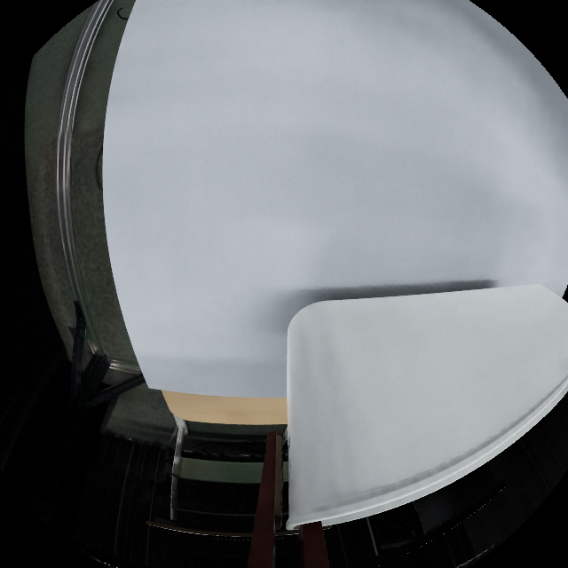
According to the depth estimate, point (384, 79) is 10.0cm from the camera.
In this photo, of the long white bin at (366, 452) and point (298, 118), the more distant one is point (298, 118).
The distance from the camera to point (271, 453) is 7.6cm.
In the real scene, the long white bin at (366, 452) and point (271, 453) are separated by 4.7cm, point to point.
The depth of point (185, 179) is 12.2cm.
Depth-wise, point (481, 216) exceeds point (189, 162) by 3.5cm.
